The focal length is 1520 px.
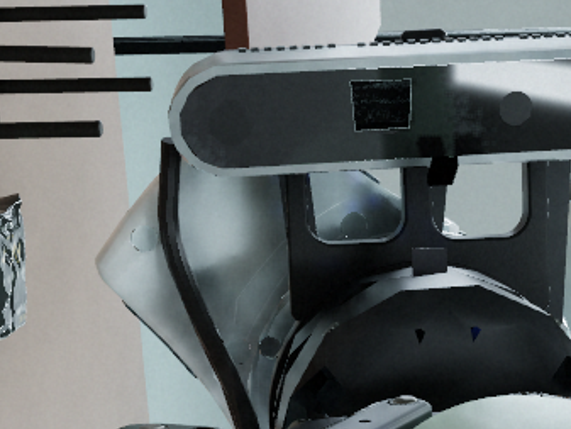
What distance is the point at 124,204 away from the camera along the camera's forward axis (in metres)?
1.203

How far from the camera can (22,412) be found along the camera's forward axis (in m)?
0.947

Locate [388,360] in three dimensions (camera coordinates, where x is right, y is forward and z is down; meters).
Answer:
(0.022, 0.322, 0.031)

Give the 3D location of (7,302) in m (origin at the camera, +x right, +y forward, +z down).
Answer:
(-0.154, 0.852, 0.049)

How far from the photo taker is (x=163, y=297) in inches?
15.14

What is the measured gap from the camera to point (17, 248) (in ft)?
2.841

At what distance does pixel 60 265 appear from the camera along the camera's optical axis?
3.385 feet

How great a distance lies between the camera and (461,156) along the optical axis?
0.344m

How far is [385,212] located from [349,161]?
4.7 cm

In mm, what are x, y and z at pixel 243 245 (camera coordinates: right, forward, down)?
(-11, 384, 8)

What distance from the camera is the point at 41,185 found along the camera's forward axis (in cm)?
99.6

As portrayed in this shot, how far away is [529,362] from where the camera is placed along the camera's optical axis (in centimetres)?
32.3

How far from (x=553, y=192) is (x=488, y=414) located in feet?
0.573

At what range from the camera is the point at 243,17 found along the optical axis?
177.7cm
